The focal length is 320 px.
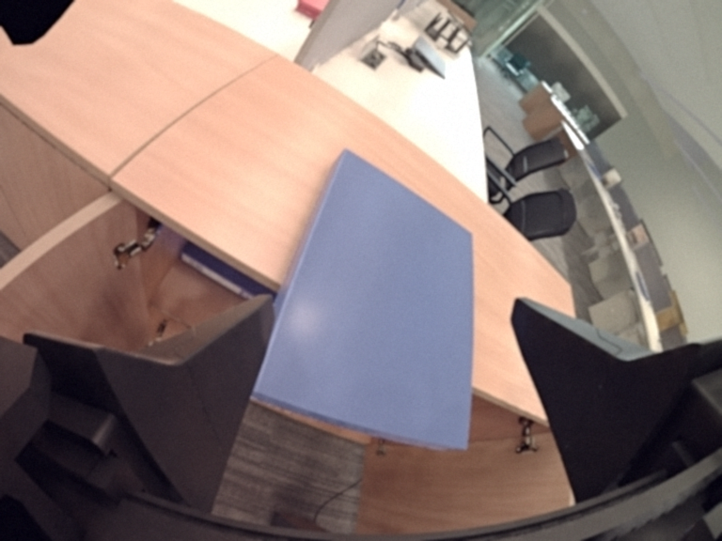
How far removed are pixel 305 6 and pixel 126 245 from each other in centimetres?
116.4

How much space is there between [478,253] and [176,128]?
19.82 inches

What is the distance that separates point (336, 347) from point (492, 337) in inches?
11.60

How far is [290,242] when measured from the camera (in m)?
0.342

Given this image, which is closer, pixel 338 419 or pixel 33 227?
pixel 338 419

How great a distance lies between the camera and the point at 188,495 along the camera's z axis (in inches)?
2.14

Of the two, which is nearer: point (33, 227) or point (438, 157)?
point (33, 227)

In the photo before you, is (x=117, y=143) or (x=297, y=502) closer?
(x=117, y=143)

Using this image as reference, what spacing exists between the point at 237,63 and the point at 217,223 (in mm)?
320

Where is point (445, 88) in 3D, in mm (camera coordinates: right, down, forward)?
(406, -877, 1352)

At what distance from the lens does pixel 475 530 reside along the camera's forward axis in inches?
1.41

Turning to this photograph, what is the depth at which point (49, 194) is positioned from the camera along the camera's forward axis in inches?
12.51

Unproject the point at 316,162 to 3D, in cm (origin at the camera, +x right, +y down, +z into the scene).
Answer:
(-6.0, -14.7, 41.8)

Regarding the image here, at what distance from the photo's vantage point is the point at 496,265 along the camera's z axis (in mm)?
560

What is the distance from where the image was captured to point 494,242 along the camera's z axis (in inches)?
23.34

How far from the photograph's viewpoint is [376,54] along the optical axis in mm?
1115

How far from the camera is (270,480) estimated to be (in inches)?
36.74
